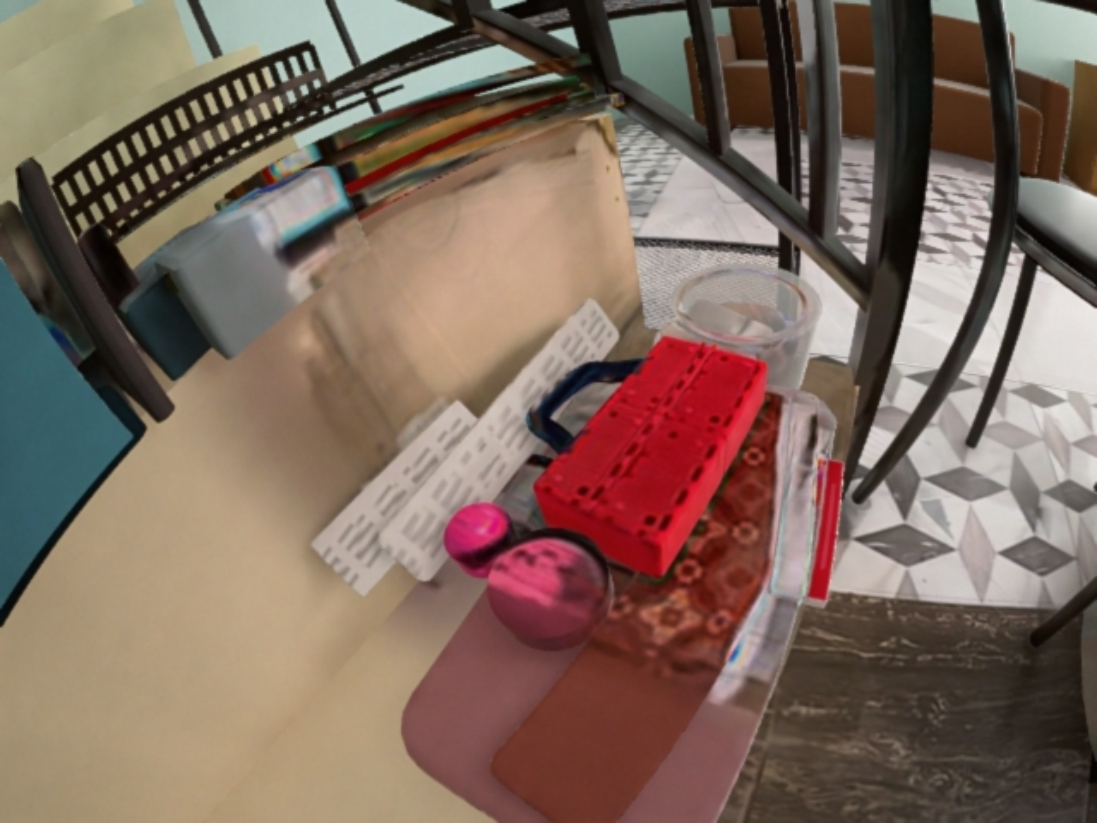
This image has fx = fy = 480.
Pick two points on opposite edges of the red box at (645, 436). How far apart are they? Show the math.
Physical size: about 15.4 cm
Endpoints: (548, 387), (723, 477)
Size in the image = sqrt((723 - 548)^2 + (477 - 387)^2) = 197 px
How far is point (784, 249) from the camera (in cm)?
47.8
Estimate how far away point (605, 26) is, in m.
0.342
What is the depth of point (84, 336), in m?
0.188
